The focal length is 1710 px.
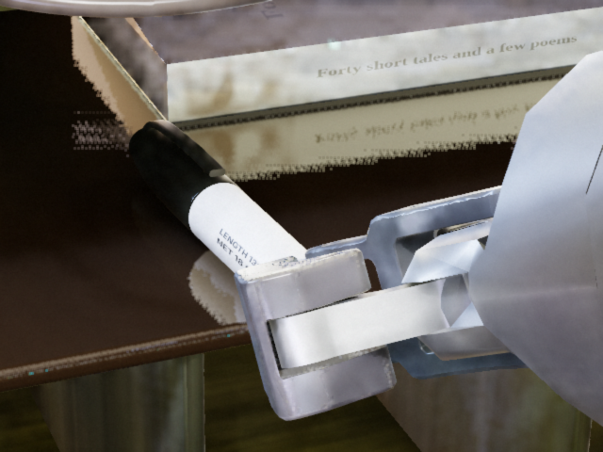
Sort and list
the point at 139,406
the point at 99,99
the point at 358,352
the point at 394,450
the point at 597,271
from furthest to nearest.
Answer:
the point at 394,450, the point at 99,99, the point at 139,406, the point at 358,352, the point at 597,271

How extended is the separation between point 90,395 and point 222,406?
0.101m

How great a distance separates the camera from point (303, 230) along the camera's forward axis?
494 mm

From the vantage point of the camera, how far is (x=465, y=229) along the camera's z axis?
0.329 metres

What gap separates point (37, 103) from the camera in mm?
574

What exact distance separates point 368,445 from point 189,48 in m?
0.167

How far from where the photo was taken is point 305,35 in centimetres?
57.1

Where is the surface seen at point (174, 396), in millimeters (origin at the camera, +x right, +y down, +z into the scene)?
(-34, 46, 459)

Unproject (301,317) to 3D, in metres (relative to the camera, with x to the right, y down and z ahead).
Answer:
(0.000, 0.017, 0.307)

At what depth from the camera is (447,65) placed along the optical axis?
58.7cm

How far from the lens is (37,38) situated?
24.74 inches

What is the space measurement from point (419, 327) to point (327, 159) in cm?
23.2

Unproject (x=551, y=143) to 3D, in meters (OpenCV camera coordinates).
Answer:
(0.042, -0.014, 0.285)

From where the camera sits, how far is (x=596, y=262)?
266mm

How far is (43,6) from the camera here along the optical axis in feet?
1.064

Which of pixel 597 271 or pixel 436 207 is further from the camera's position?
pixel 436 207

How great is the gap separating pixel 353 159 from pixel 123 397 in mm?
104

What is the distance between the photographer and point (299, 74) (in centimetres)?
56.6

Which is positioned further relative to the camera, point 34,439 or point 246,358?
point 246,358

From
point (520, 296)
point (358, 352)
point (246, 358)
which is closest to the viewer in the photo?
point (520, 296)

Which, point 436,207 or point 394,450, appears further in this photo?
point 394,450

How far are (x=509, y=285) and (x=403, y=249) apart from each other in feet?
0.204

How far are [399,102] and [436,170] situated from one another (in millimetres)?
55
